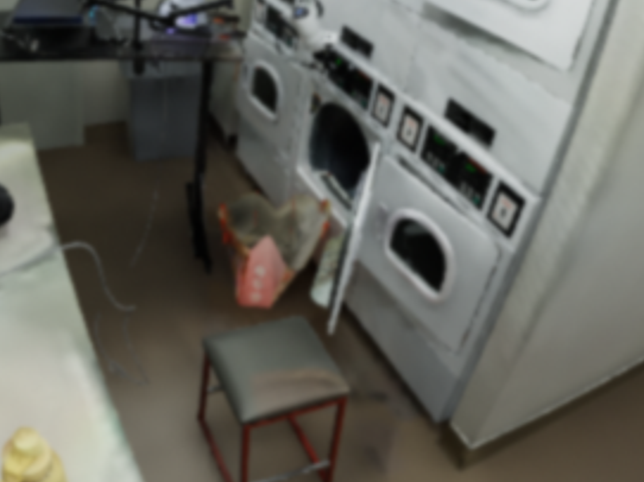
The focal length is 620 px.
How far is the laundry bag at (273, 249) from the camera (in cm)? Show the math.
Physical size ≈ 43.5 cm
Opposite edges: (271, 303), (275, 209)
Size in pixels = sqrt((275 - 271)^2 + (303 - 209)^2) = 94 px
Depth = focal length * physical size / size in pixels = 620 * 43.5 / 94 = 286.9 cm
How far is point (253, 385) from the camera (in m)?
1.697
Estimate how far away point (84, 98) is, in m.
3.454
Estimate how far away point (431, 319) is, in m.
2.131
